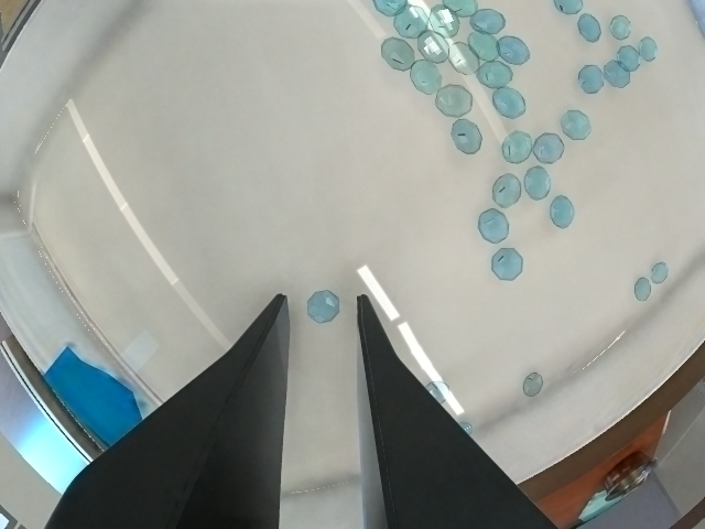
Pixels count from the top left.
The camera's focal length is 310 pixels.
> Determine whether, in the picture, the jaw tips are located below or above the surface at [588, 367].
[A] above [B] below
A
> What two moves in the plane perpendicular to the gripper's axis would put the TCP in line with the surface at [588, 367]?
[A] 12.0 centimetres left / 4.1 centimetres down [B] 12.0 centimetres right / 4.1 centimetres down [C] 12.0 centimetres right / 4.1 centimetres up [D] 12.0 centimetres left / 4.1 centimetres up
B
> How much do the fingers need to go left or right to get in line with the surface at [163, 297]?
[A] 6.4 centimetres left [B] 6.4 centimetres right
A
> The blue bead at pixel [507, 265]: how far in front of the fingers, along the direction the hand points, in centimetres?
0.7 centimetres
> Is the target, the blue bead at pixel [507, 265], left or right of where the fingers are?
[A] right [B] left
A
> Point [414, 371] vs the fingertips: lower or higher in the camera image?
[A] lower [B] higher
A
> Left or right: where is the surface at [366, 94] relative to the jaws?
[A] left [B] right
B
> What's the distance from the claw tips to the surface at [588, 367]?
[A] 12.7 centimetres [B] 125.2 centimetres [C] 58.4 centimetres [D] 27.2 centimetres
A
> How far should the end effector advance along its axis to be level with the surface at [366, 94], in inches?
0.7 inches
